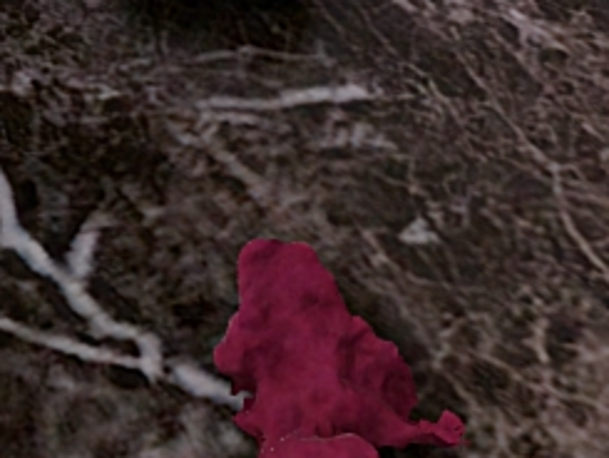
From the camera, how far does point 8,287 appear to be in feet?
1.007

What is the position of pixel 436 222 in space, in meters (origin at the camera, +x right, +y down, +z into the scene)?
(0.031, -0.001, 0.320)

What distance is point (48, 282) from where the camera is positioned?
12.12 inches

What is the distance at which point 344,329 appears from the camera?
0.937ft

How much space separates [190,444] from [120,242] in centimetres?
5.4

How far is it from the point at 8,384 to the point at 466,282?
0.102 meters

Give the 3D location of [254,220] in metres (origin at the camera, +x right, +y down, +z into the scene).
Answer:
(-0.012, -0.002, 0.319)

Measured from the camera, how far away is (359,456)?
10.14 inches

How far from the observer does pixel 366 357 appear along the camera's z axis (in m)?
0.287

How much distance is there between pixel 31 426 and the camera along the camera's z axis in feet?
0.939

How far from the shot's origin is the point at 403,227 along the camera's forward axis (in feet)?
1.046

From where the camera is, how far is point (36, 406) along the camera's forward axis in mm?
289

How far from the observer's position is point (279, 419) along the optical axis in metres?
0.277

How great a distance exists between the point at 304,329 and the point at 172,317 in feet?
0.114

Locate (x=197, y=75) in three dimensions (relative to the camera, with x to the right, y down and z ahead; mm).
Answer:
(-27, -39, 346)
